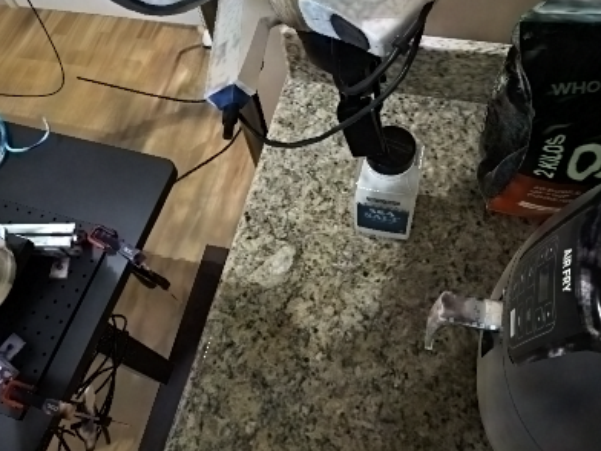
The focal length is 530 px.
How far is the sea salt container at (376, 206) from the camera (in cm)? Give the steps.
Real size ≈ 7.1 cm
Opposite edges: (354, 181), (416, 192)
Size in the image = √((416 − 354)² + (192 − 181)²) = 63 px
Distance from the camera = focal length × real size ÷ size in the image = 530 × 7.1 ÷ 63 = 59.7 cm
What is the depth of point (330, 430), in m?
0.60
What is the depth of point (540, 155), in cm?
57.7
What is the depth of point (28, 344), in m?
0.80
